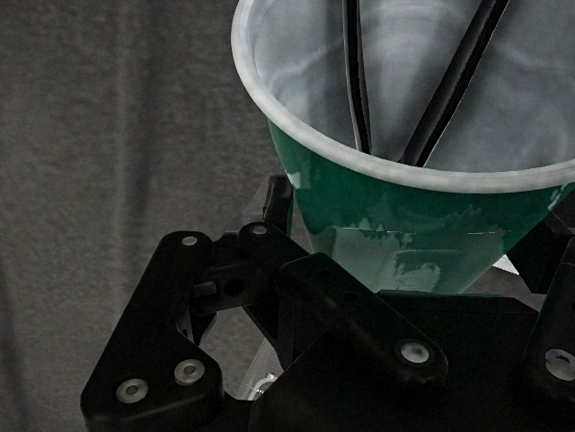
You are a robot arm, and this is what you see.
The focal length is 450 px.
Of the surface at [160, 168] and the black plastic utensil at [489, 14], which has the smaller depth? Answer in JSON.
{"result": "black plastic utensil at [489, 14]"}
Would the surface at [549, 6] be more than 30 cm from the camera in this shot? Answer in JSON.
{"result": false}
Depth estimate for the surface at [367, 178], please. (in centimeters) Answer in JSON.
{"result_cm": 8.9}
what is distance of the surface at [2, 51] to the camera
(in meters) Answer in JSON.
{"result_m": 0.242}
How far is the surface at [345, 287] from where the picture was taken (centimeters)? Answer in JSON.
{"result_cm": 9.5}
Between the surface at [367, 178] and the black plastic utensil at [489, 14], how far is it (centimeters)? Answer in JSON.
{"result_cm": 7.7}
